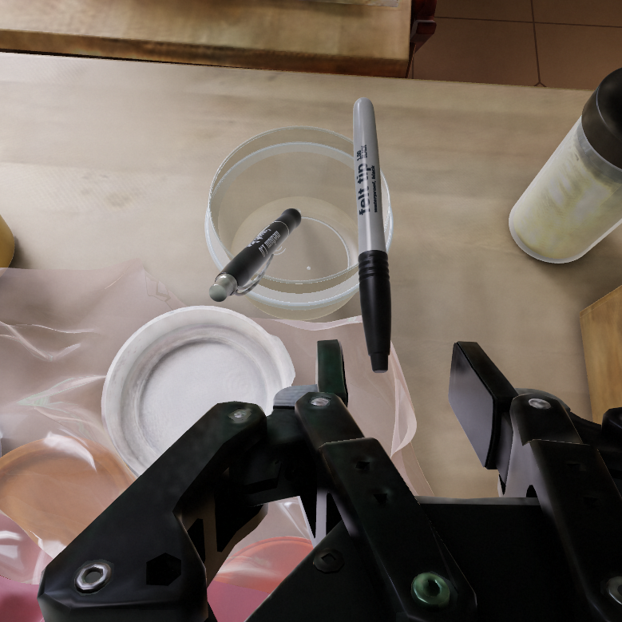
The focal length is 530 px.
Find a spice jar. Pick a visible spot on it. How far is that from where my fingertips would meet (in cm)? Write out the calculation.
Where the fingertips would meet: pixel (391, 368), depth ≈ 17.0 cm
Spice jar: pixel (547, 223), depth ≈ 27.8 cm
Ahead = object depth − fingertip depth = 27.8 − 17.0 = 10.8 cm
Right of the fingertips ≈ 10.4 cm
Down from the fingertips ≈ -6.3 cm
Total distance = √(ahead² + right² + down²) = √(10.8² + 10.4² + (-6.3)²) = 16.3 cm
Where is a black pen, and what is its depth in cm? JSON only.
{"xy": [251, 259], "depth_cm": 21.4}
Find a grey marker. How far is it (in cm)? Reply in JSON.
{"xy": [371, 210], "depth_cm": 23.1}
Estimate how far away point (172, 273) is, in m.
0.31
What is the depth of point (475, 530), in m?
0.09
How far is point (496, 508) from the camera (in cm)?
9.3
